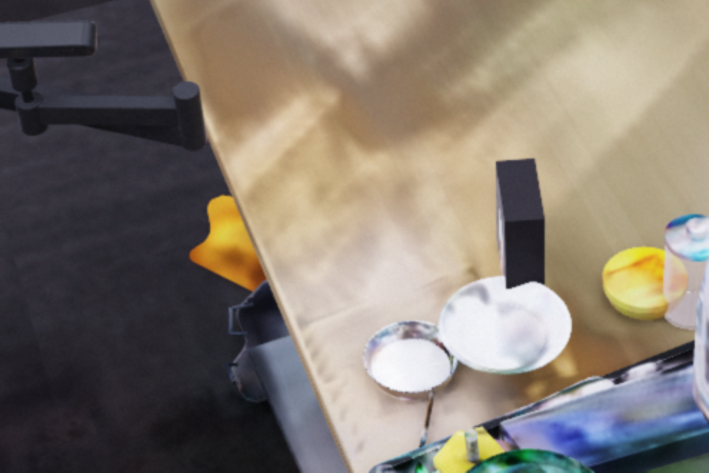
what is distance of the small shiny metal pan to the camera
7.4ft
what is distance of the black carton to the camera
7.3ft
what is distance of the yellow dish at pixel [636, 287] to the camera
7.3ft
